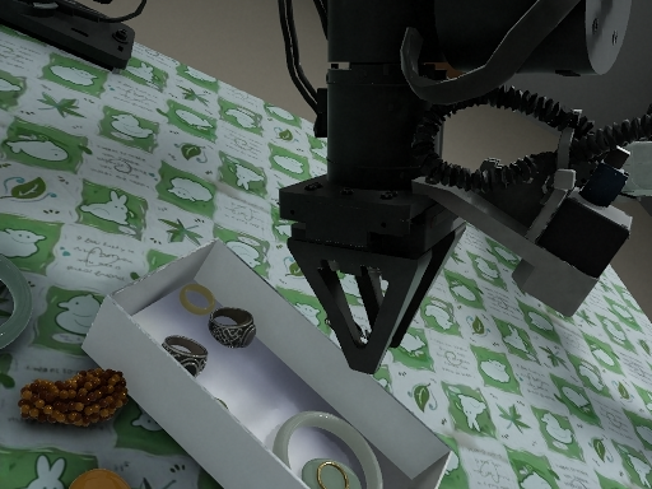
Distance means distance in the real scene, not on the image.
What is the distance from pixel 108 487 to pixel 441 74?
24.0 centimetres

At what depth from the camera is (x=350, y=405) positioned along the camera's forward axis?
37.0 cm

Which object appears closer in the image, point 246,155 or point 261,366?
point 261,366

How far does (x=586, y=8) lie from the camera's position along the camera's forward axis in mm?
204

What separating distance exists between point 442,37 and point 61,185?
27.4 cm

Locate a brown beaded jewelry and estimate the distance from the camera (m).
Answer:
(106,390), 0.294 m

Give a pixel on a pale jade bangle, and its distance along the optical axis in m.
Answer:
(282, 437), 0.327 m

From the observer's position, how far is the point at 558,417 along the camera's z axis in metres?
0.525

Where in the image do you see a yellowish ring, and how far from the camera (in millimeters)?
[186,303], 366 millimeters

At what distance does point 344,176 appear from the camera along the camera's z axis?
0.933 feet

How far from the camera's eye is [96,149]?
0.444 metres

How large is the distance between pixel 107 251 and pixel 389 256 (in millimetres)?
196

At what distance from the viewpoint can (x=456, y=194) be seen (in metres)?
0.265

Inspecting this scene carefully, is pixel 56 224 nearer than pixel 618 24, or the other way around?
pixel 618 24

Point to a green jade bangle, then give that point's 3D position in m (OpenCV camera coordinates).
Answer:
(13,326), at (-0.151, 0.040, 0.292)

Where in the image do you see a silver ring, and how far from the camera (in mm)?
(245, 326), 362 mm

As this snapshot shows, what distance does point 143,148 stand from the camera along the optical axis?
1.564 ft

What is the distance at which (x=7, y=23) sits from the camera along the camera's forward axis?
0.491m

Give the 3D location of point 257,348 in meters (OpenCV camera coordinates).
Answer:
(-0.043, 0.065, 0.379)

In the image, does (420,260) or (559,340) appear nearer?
(420,260)

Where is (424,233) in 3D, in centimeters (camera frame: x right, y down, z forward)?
(4.4, -0.5, 27.0)

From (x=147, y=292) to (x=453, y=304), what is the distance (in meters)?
0.320
